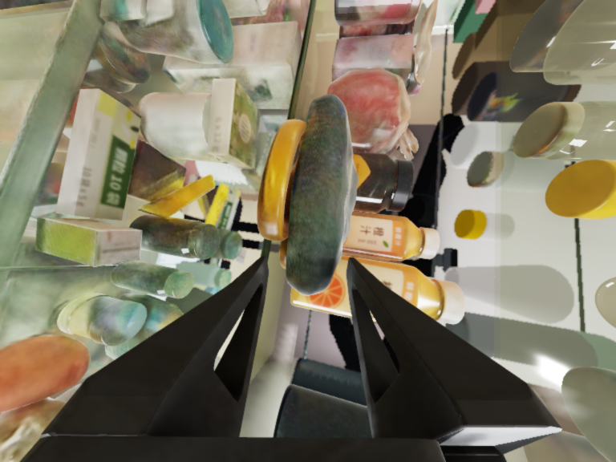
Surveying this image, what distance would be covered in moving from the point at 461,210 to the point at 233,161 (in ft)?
1.139

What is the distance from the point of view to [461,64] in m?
0.297

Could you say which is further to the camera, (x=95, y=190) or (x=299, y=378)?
(x=299, y=378)

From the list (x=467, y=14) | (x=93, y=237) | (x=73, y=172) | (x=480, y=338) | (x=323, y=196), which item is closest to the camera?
(x=323, y=196)

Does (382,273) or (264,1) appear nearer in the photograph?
(382,273)

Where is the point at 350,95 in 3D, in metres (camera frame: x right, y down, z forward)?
(0.052, -0.168, 0.225)

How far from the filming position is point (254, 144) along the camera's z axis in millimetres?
309

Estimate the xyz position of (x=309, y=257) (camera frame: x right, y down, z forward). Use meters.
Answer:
(0.001, 0.014, 0.097)

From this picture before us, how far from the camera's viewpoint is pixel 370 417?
0.250ft

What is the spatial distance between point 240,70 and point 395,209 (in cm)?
30.1

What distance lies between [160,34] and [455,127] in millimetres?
418

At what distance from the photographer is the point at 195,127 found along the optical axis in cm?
24.1

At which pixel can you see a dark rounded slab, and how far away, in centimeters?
(327, 116), 11.8 centimeters

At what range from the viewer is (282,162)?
9.0 centimetres

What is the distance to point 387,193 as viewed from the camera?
0.725 ft

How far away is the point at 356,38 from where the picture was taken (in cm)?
26.0

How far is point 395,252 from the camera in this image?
222 mm

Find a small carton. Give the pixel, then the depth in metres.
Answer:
(56, 234), 0.182 metres

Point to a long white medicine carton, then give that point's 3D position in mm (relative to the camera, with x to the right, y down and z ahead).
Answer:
[105, 140], at (-236, -105, 211)

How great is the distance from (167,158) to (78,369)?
29.8cm
